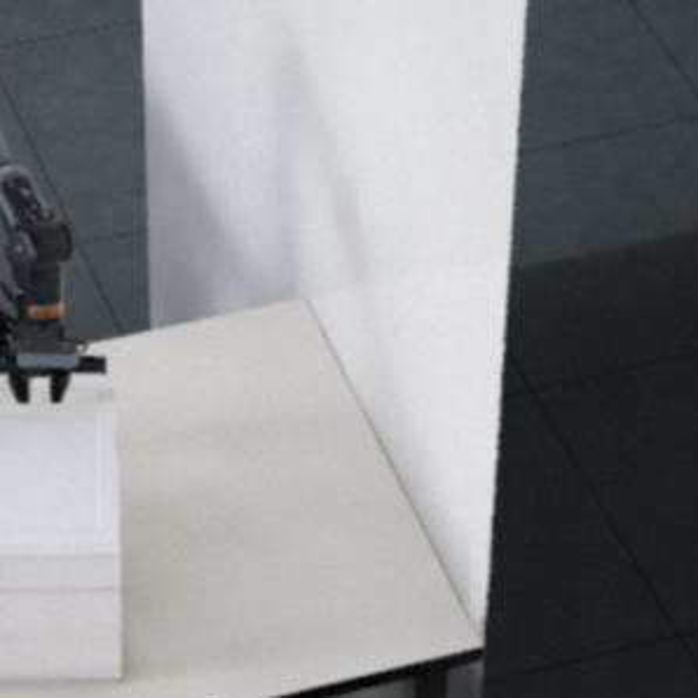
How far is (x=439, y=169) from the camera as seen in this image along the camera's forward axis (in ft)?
13.163

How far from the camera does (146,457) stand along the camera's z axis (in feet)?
14.646

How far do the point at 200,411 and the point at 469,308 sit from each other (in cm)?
64.1

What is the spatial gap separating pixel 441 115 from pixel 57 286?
56.5 cm

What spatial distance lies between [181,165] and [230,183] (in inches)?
11.68

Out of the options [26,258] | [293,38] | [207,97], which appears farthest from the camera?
[207,97]

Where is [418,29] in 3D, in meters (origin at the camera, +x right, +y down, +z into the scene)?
(0.079, -0.367, 3.983)

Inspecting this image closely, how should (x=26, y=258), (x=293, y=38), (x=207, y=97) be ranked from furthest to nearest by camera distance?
(x=207, y=97)
(x=293, y=38)
(x=26, y=258)

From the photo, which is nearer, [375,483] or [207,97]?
[375,483]

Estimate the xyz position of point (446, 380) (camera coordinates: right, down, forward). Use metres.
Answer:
(0.117, 0.038, 4.155)

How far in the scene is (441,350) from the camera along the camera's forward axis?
4148mm

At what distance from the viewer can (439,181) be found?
4.021 m

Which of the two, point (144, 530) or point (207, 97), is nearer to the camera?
point (144, 530)

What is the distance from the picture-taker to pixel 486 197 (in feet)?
12.674

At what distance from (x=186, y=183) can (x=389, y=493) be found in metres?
1.008

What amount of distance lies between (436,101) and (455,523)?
0.566m

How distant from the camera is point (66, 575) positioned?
4.043 metres

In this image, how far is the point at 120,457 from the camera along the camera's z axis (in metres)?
4.463

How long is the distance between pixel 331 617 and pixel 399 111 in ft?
2.076

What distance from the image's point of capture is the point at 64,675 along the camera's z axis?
415.1 centimetres

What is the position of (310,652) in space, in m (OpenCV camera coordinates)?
(-0.047, 0.370, 4.206)

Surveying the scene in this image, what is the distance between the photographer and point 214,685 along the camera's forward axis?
416.0 centimetres

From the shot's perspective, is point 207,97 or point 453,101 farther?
point 207,97
